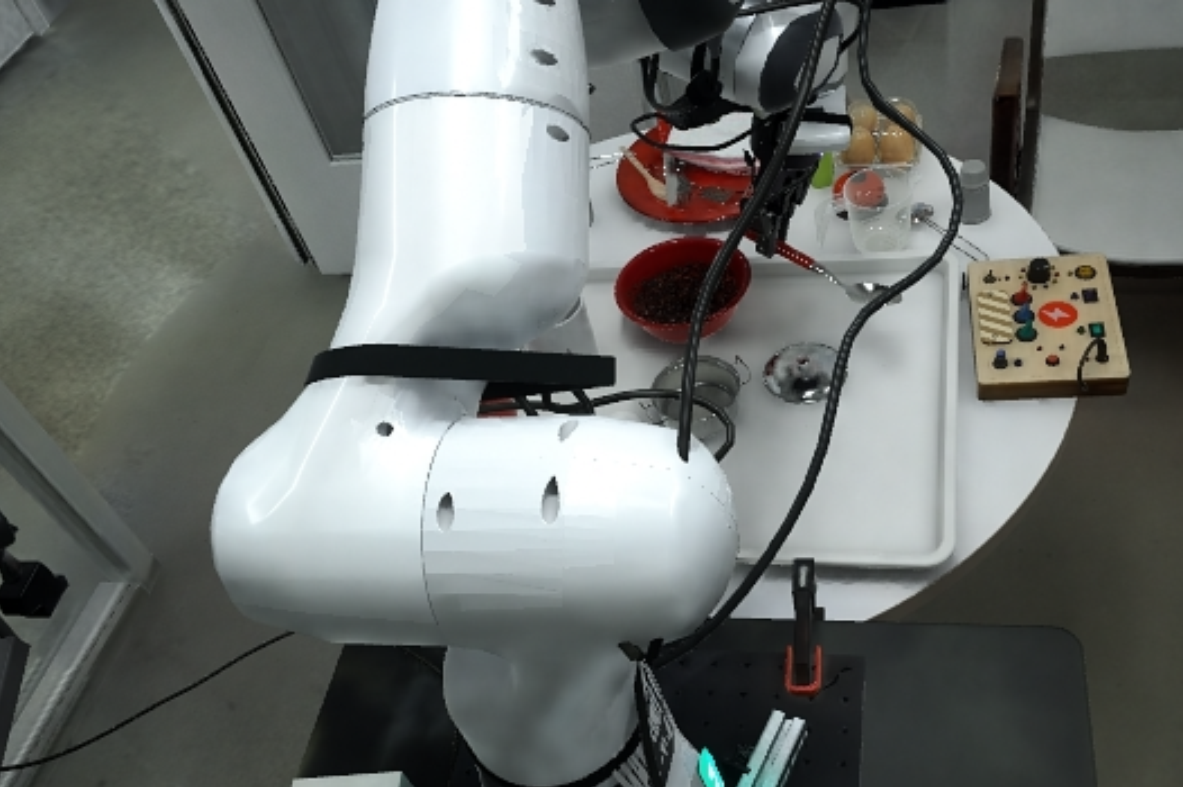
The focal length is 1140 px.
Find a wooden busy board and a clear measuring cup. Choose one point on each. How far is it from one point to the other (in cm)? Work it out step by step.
Wooden busy board: at (1015, 331), depth ~ 123.1 cm
Clear measuring cup: at (871, 190), depth ~ 139.4 cm
Gap in the image plane ~ 22.5 cm
Depth gap = 139.4 - 123.1 = 16.3 cm
Total distance = sqrt(gap in the image plane**2 + depth gap**2) = sqrt(22.5**2 + 16.3**2) = 27.8 cm
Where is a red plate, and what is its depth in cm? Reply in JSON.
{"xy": [700, 207], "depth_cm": 152.5}
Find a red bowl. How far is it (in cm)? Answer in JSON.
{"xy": [655, 261], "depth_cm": 139.9}
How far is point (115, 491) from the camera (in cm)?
249.2
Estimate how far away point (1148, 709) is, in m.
1.72
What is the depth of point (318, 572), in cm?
51.0
